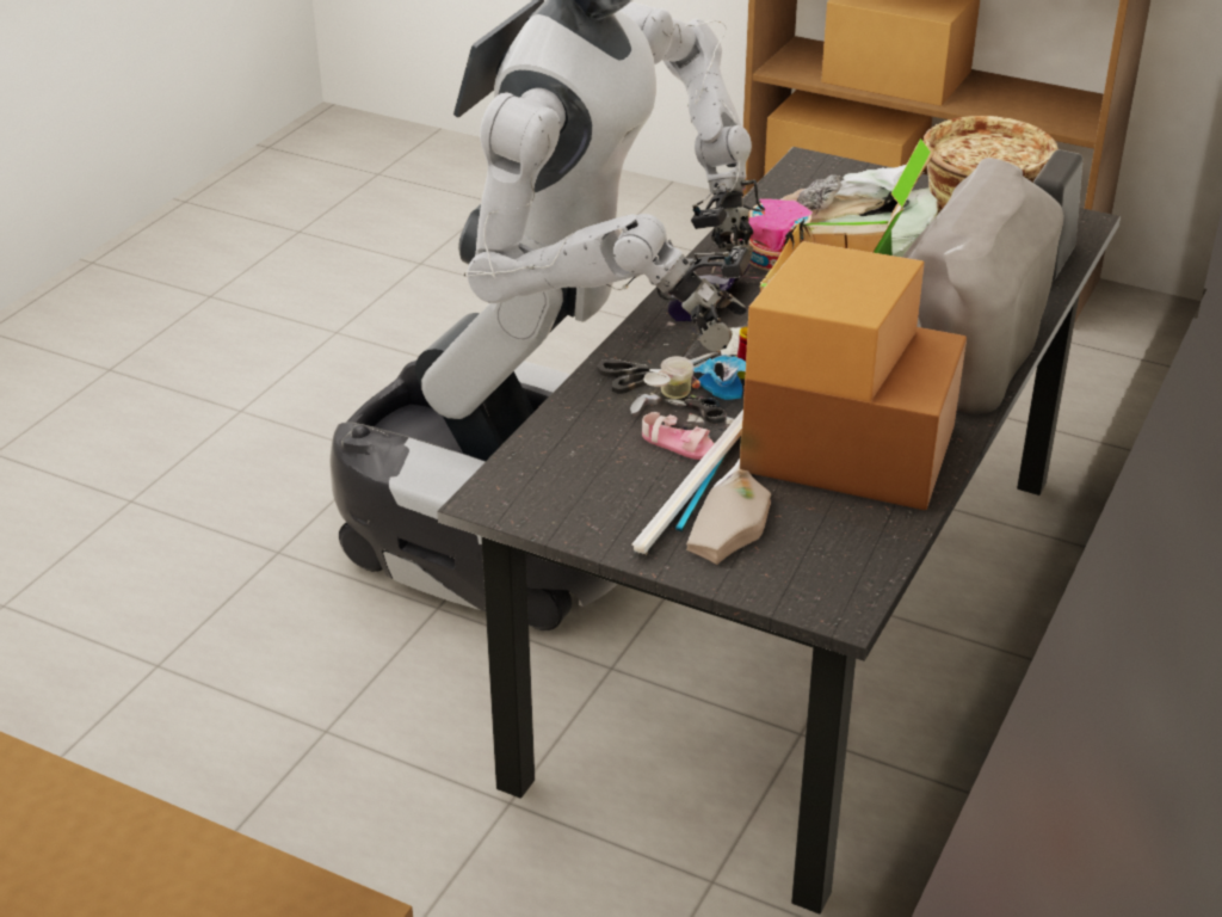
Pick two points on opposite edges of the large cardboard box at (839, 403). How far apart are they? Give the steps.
Actual span: about 40.3 cm
Endpoints: (744, 386), (954, 424)
Span in the image = sqrt((954 - 744)^2 + (424 - 386)^2) = 213 px
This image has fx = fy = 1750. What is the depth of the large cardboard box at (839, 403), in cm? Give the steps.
Depth = focal length * actual span / span in the image = 1750 * 40.3 / 213 = 331.1 cm
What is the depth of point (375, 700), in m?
3.79
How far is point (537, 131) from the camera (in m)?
3.18
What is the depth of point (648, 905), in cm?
333.2
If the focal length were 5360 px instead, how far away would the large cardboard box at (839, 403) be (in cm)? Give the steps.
Depth = focal length * actual span / span in the image = 5360 * 40.3 / 213 = 1014.1 cm
